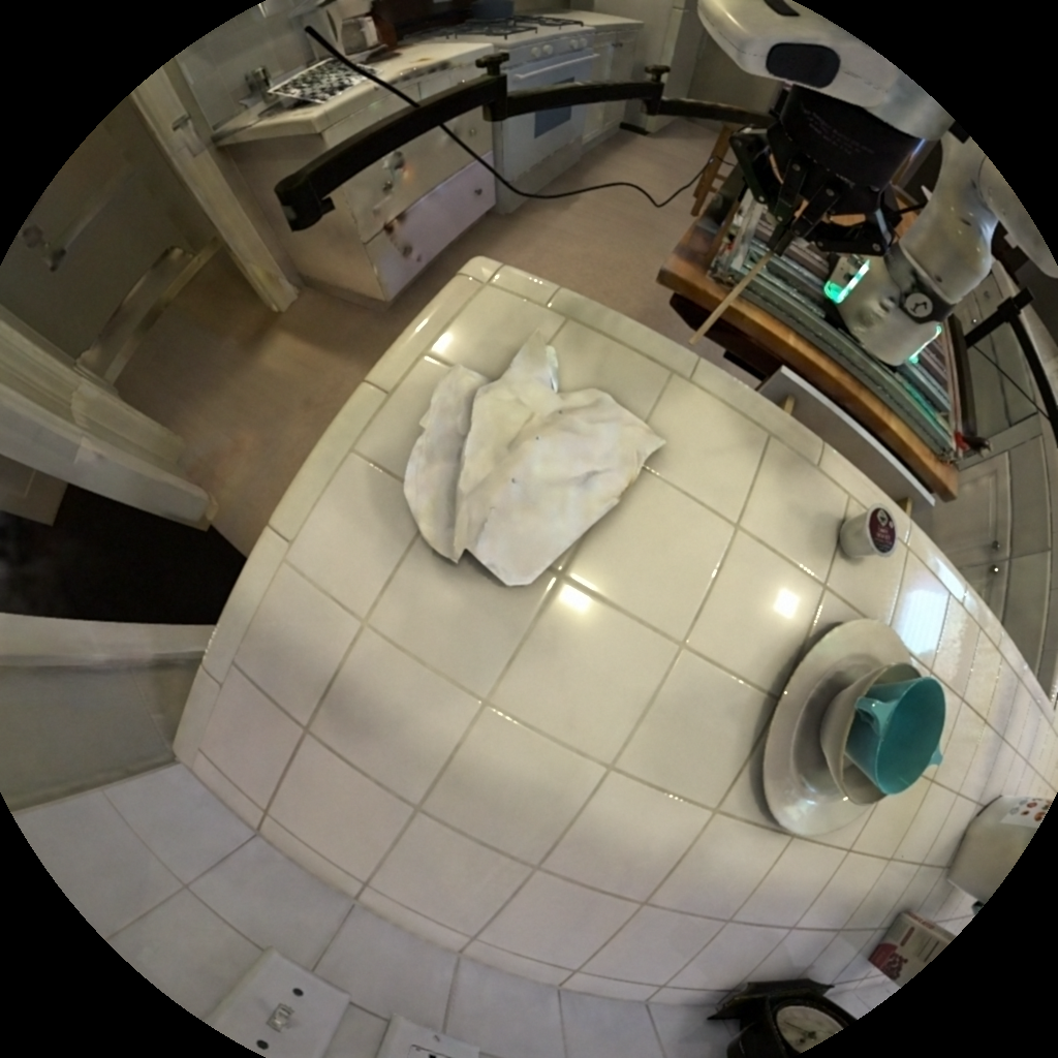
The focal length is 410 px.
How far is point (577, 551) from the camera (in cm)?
30.8
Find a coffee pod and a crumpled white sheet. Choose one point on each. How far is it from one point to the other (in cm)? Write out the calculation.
Coffee pod: at (867, 535), depth ≈ 26.8 cm
Crumpled white sheet: at (573, 465), depth ≈ 29.3 cm
Difference in the image plane ≈ 26.5 cm
Depth difference = 29.3 - 26.8 = 2.5 cm
Total distance = sqrt(difference in the image plane^2 + depth difference^2) = sqrt(26.5^2 + 2.5^2) = 26.6 cm
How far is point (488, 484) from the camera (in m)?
0.28
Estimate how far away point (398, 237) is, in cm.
112.7
